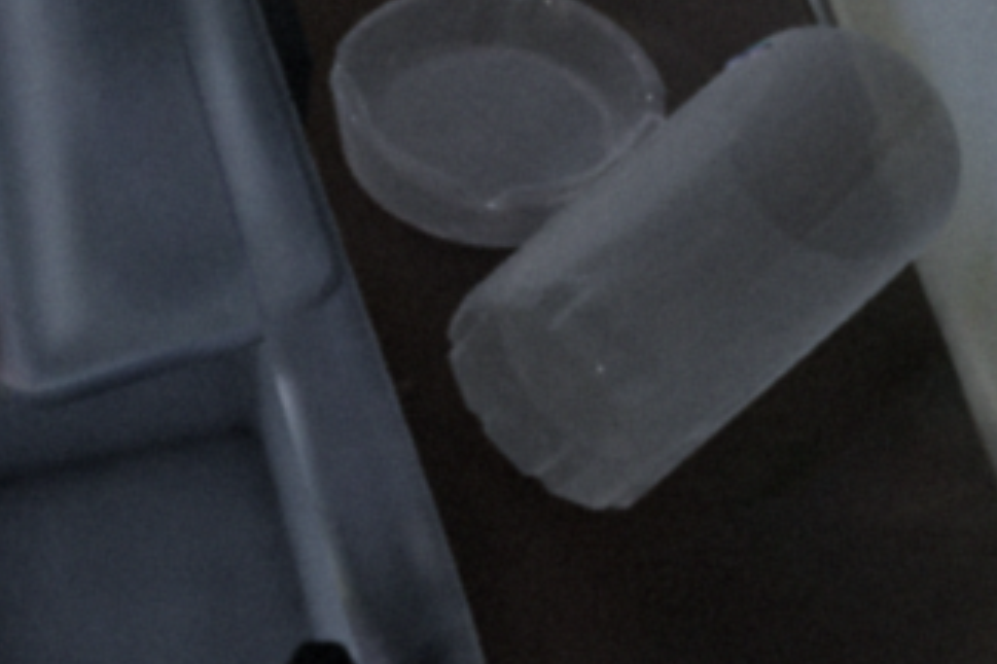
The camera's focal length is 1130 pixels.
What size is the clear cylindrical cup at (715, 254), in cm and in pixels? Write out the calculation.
Physical size ≈ 13.5 cm
Opposite edges: (497, 446), (921, 74)
Apparent size = √((921 − 497)² + (446 − 74)²) = 564 px
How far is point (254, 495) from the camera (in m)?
0.277
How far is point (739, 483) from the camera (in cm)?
29.0
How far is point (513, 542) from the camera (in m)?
0.277
